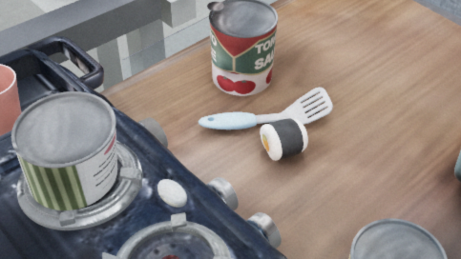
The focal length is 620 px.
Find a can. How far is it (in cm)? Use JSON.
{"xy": [67, 152], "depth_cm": 39.8}
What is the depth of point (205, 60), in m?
0.637
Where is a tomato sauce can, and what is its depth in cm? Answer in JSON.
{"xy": [251, 62], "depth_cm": 57.0}
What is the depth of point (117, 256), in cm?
40.2
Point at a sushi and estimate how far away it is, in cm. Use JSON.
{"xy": [284, 137], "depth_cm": 51.5}
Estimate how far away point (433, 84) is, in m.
0.628
